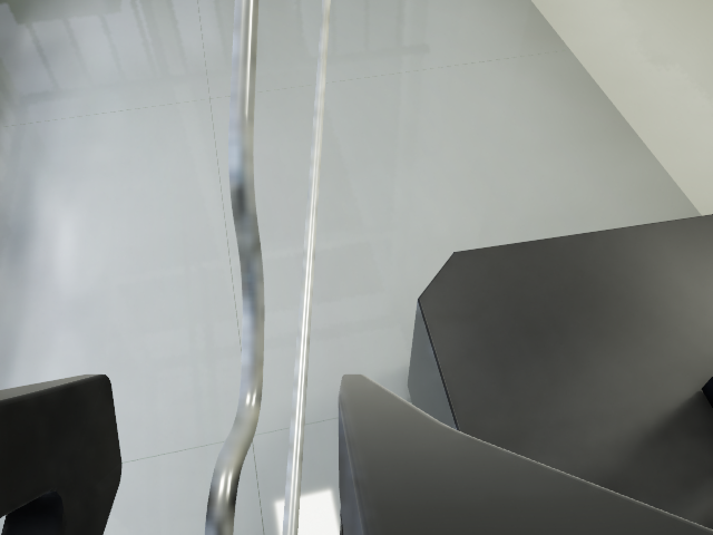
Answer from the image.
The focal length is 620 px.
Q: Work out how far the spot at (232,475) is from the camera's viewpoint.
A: Depth: 60 millimeters.
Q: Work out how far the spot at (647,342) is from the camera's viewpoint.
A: Depth: 686 millimeters.
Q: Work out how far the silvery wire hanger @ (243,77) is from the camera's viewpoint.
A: Depth: 66 millimeters.
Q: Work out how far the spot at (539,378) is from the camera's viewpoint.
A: Depth: 659 millimeters.
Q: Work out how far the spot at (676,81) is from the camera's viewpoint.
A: Depth: 1395 millimeters.
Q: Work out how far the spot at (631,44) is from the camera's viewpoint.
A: Depth: 1493 millimeters.
